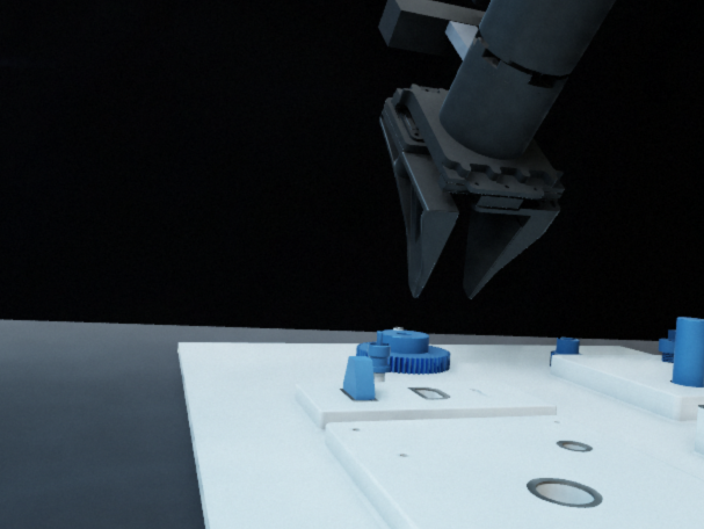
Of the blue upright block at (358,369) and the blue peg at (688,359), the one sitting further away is the blue peg.
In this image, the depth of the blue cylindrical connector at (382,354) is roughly 0.335 m.
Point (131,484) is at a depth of 0.212 m.
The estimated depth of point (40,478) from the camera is 0.212 m.
